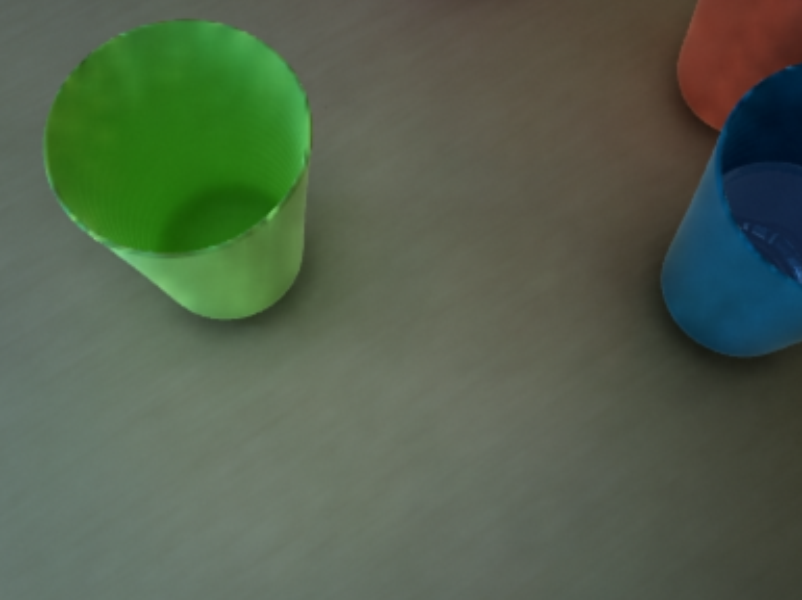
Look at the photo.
Q: So how far away from us is the green plastic cup seen at (211, 155) in this picture?
A: 29.2 centimeters
Q: Give me the width of the green plastic cup seen at (211, 155), please.
A: 8.3 centimeters
